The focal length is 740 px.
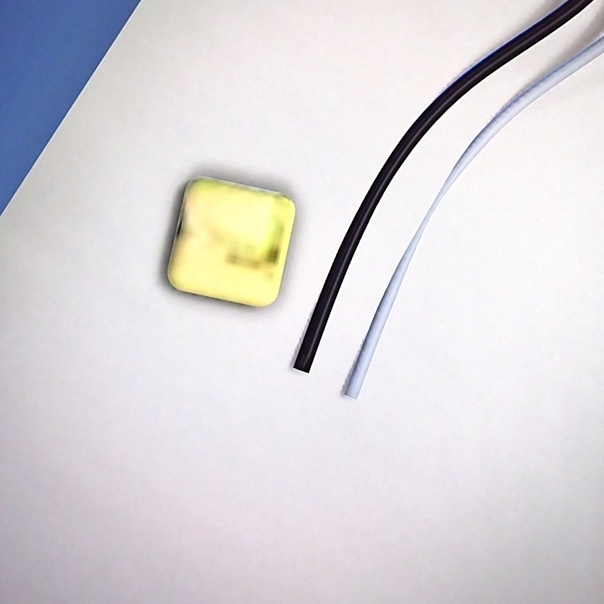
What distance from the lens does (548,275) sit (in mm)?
288

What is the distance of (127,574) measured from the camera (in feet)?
0.906

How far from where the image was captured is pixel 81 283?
11.00 inches

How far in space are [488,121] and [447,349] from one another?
9.1 centimetres

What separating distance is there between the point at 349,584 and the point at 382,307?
10.5cm

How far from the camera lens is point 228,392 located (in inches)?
11.04

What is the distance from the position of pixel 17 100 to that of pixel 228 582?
187 mm

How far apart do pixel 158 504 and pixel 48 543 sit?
4.3 cm

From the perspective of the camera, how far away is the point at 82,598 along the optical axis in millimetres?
275

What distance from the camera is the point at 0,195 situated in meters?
0.269

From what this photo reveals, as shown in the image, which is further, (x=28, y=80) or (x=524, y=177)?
(x=524, y=177)

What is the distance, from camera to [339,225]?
0.934ft

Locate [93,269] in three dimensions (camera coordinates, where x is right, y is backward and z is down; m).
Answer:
(-0.079, -0.280, -0.012)

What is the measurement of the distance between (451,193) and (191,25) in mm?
120

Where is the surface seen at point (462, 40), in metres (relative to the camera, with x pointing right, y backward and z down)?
(0.063, -0.290, -0.104)

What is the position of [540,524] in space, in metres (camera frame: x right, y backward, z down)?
(0.092, -0.284, 0.086)

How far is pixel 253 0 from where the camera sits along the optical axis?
286 millimetres

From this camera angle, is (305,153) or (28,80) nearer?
(28,80)

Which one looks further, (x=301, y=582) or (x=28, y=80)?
(x=301, y=582)

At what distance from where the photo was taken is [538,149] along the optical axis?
11.40 inches

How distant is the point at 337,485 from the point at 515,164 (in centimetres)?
14.3
